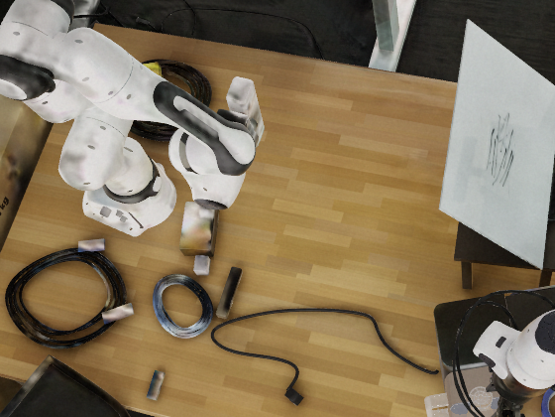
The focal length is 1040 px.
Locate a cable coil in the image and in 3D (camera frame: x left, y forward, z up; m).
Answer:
(188, 280), at (0.197, 2.303, -0.159)

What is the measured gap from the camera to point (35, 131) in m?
2.549

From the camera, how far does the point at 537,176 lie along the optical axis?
201.4cm

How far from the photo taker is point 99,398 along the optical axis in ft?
7.042

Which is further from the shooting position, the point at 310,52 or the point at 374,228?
the point at 310,52

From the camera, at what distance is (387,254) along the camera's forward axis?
2260 mm

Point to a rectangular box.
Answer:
(200, 222)

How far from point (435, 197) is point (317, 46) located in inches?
48.12

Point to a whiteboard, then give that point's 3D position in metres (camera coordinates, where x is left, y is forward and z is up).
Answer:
(497,157), at (-0.411, 1.941, 0.096)

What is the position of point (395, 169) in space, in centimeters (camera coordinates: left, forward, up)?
(-26.7, 234.1, 8.8)

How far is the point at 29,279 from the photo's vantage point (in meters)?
2.379

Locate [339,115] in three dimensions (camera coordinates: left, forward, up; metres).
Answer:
(-0.145, 2.424, 0.216)

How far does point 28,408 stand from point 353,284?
0.722 meters

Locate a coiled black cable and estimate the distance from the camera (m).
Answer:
(82,247), 2.374 m

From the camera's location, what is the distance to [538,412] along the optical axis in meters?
2.064

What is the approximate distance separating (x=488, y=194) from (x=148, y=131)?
921 millimetres

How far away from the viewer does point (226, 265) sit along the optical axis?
231.7cm

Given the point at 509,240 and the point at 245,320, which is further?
the point at 245,320

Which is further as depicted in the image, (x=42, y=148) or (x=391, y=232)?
(x=42, y=148)

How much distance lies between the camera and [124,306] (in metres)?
2.295

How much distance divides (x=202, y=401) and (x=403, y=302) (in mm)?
476
